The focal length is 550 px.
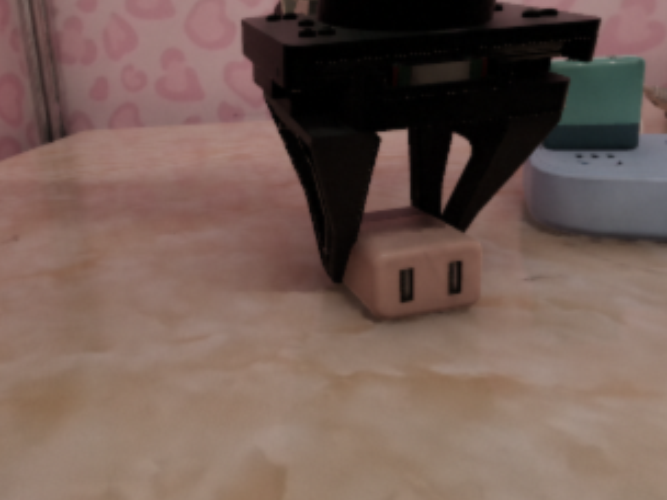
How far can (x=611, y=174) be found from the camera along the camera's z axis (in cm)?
26.8

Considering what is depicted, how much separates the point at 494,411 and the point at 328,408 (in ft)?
0.143

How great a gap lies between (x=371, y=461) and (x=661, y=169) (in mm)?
198

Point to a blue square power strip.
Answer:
(665, 169)

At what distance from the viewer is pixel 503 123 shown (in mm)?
187

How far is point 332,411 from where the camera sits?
0.163 m

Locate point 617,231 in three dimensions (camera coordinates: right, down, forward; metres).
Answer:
(0.116, -0.013, 0.275)

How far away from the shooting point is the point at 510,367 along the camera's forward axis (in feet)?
0.610

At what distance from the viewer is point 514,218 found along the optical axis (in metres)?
0.311

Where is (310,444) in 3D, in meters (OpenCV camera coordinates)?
(-0.009, 0.048, 0.150)

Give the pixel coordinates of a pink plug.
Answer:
(417, 281)

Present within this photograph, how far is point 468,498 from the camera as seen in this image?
0.454ft

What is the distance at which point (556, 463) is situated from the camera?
0.150 metres

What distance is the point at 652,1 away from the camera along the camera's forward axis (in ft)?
2.200
